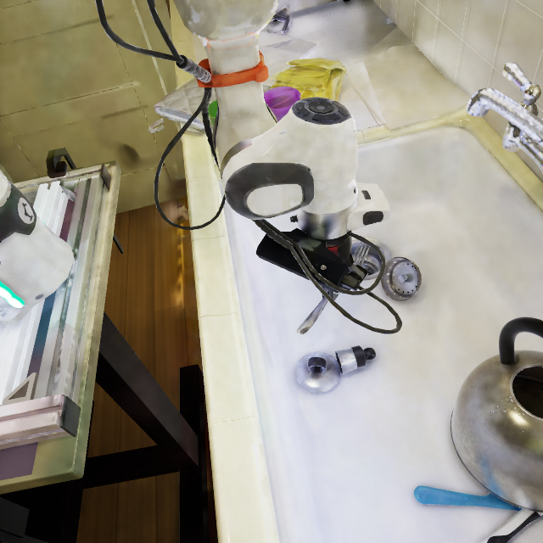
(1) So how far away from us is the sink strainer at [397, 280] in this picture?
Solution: 83.7 cm
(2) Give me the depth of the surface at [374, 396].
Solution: 71.5 cm
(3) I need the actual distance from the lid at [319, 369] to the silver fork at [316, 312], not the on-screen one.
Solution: 9.6 cm
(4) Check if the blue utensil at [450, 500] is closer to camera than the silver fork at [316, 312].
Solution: yep
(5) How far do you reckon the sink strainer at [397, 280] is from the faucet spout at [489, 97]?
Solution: 36.1 cm
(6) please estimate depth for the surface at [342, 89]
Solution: 97.8 cm
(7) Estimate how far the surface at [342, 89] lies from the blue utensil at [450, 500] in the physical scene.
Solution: 79.6 cm
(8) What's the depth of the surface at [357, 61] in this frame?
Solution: 104.5 cm
